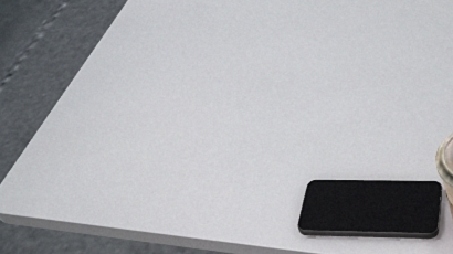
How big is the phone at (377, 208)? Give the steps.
True span ~ 17.0 cm
Edge pixels: (301, 206), (440, 210)
Apparent span = sqrt((440 - 301)**2 + (210 - 206)**2) = 139 px
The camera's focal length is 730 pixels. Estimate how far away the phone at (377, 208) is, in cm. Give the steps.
Depth = focal length * true span / apparent span = 730 * 17.0 / 139 = 89.3 cm
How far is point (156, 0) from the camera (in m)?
1.261
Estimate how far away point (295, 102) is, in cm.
104.3
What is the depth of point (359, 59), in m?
1.082
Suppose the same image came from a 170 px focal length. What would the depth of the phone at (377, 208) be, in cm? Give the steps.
Depth = focal length * true span / apparent span = 170 * 17.0 / 139 = 20.8 cm
